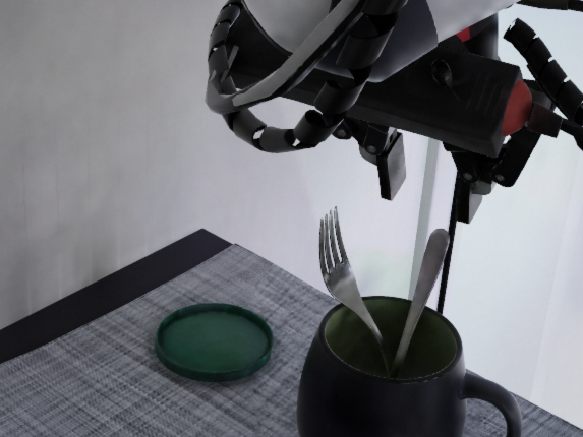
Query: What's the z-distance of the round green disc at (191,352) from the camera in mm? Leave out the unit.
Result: 942
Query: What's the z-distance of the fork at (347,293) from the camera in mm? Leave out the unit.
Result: 817
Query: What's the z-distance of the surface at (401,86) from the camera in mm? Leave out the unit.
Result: 561
